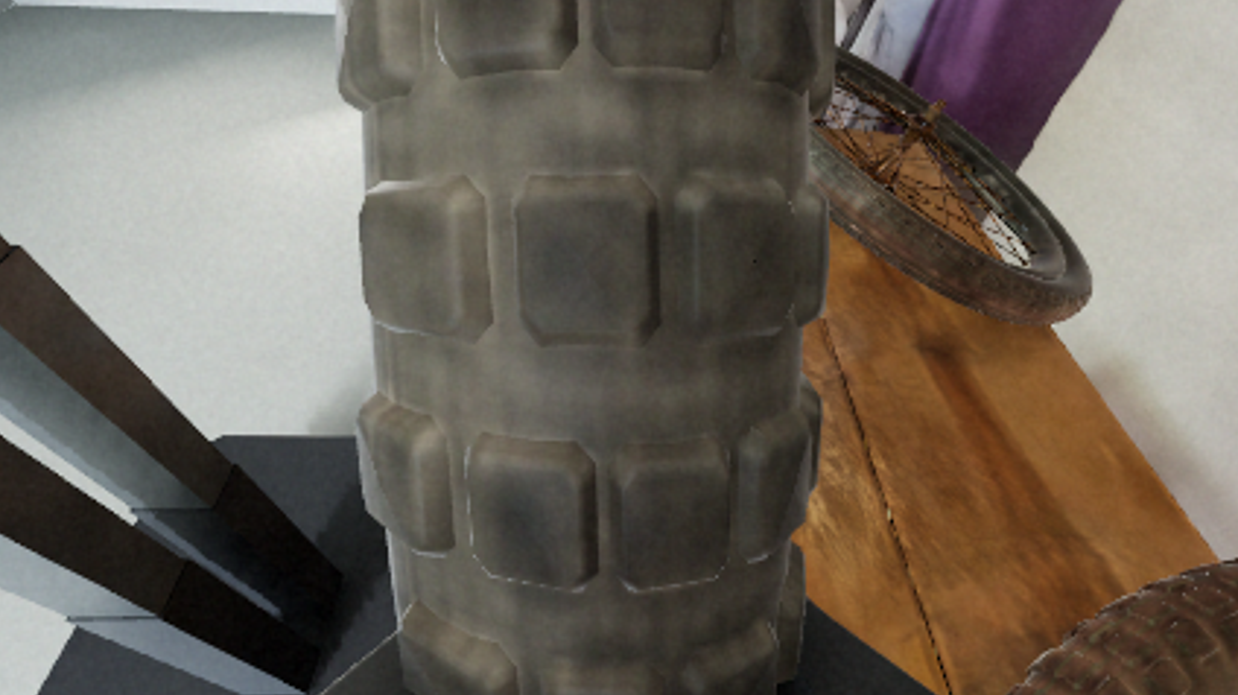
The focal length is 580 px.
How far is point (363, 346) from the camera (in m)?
1.444
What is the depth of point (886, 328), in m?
0.592
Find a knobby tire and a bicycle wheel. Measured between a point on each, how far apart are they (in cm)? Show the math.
Knobby tire: at (608, 404), depth ≈ 4.5 cm
Bicycle wheel: at (1049, 249), depth ≈ 65.3 cm
Gap across the image ≈ 48.3 cm
Depth gap = 65.3 − 4.5 = 60.8 cm
Distance = √(gap across the image² + depth gap²) = √(48.3² + 60.8²) = 77.7 cm
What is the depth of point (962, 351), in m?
0.574
